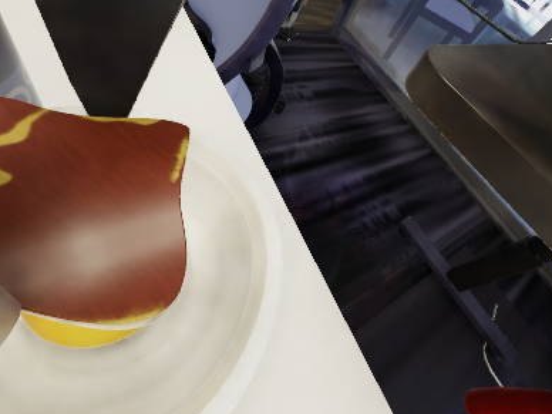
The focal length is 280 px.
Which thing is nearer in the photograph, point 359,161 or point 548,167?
point 548,167

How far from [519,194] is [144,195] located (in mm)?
124

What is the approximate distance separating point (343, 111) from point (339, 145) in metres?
0.286

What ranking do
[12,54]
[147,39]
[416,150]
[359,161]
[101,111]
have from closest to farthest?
[147,39] < [101,111] < [12,54] < [359,161] < [416,150]

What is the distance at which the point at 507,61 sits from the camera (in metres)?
0.137

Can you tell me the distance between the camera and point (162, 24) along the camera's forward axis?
2.81 inches

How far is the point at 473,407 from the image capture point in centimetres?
21.1

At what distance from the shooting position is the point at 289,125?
136.2 centimetres

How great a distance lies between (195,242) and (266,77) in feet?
2.415

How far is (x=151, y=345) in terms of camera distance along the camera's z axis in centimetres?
15.5

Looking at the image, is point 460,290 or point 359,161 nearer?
point 460,290

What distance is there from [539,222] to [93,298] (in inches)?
5.31

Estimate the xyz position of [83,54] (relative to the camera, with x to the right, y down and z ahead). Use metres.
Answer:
(-0.053, -0.043, 0.079)

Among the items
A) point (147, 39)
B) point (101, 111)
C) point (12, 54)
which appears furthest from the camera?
point (12, 54)

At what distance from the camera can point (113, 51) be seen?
0.255 ft

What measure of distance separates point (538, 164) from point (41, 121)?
15.6 centimetres

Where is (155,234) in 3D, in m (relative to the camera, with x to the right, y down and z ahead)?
(-0.032, 0.007, 0.080)

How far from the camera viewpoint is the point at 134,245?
77 millimetres

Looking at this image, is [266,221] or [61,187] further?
[266,221]

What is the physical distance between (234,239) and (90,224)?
9.6 cm

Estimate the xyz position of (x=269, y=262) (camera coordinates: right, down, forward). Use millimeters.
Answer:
(-2, 25, 134)

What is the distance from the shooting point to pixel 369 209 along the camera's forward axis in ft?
4.111

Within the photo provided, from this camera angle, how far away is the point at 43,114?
0.085 m
